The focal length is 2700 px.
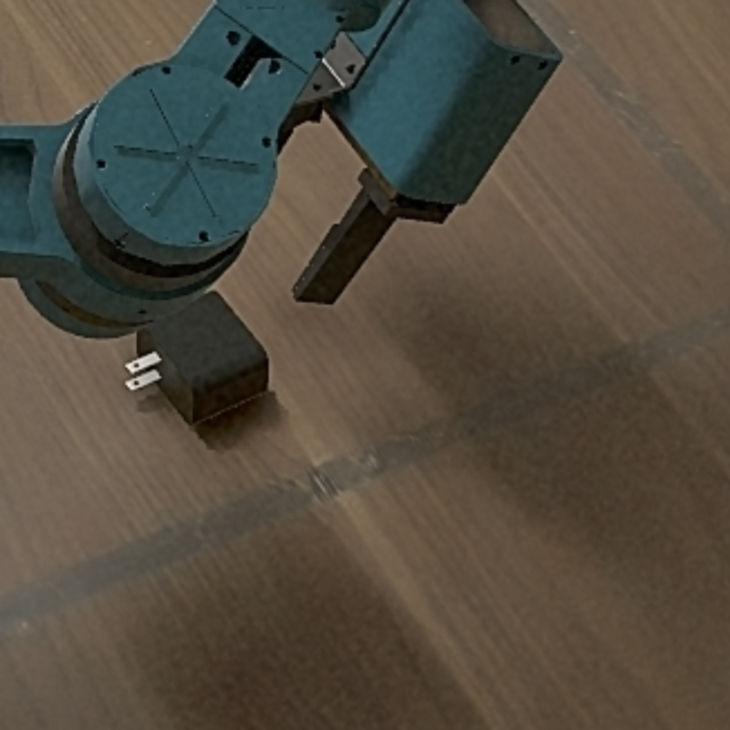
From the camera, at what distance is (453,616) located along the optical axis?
1.215 m

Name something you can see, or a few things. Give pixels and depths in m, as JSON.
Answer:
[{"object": "black power adapter", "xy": [220, 377], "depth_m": 1.260}]

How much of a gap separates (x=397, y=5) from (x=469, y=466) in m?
0.225

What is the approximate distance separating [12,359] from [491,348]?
0.763 feet

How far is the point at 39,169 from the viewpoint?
3.454 feet

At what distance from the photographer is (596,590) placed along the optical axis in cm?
123.0

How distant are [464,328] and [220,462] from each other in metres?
0.148

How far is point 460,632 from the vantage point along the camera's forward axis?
3.968 feet

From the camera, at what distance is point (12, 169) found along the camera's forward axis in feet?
3.477

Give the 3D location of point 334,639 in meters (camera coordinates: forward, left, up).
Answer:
(1.202, 0.013, -0.122)

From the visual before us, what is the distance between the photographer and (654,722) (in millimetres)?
1185

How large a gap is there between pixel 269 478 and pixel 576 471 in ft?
0.476

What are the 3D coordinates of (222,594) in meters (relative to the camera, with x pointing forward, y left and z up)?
(1.214, 0.064, -0.103)

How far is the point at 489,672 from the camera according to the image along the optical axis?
3.924ft

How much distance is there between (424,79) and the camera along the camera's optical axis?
3.851ft
